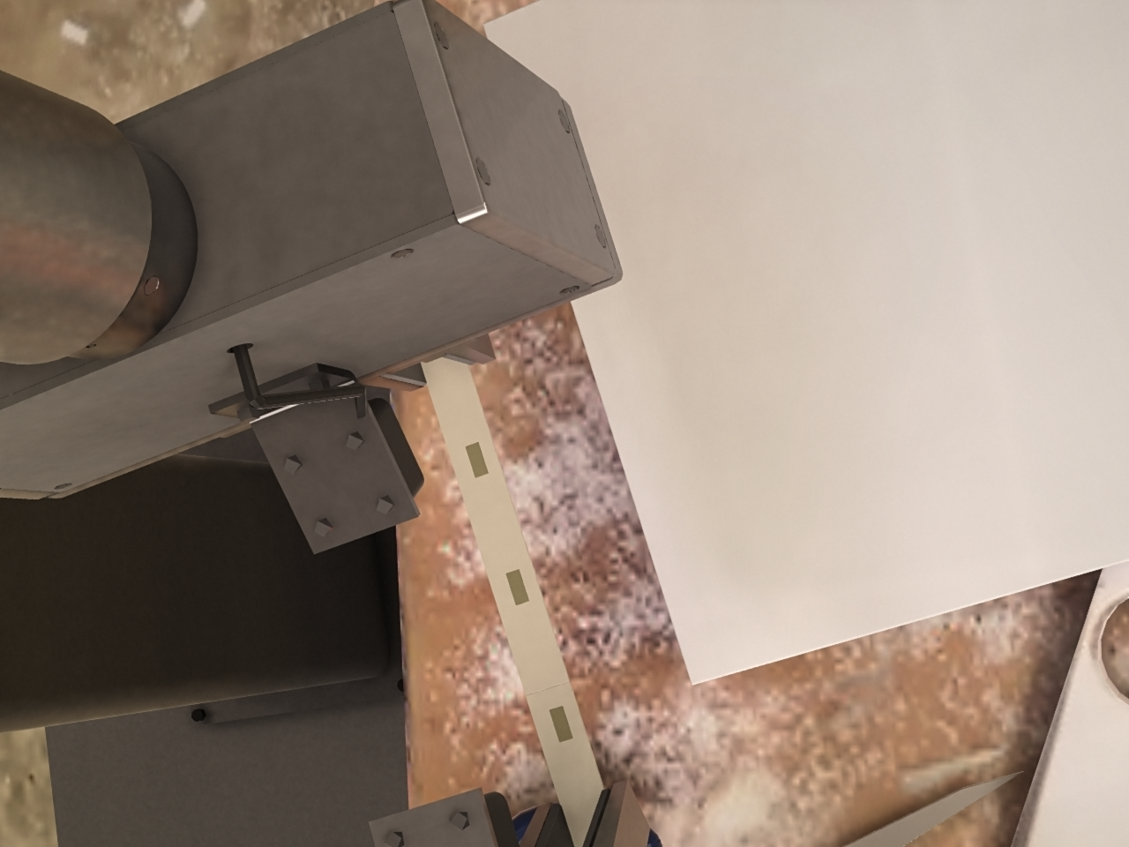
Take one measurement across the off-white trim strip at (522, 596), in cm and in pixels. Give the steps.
True size ≈ 1.3 cm
Edge pixels: (496, 605), (541, 591)
Size in the image = sqrt((541 - 496)^2 + (605 - 591)^2) = 47 px
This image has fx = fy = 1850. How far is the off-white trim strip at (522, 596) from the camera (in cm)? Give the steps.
Depth = focal length * true size / size in the image = 1850 * 1.3 / 47 = 51.2 cm
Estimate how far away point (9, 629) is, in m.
0.970
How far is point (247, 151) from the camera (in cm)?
34.0
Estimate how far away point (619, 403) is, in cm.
51.6
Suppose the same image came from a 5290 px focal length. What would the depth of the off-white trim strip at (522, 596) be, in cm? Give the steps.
Depth = focal length * true size / size in the image = 5290 * 1.3 / 47 = 146.3 cm
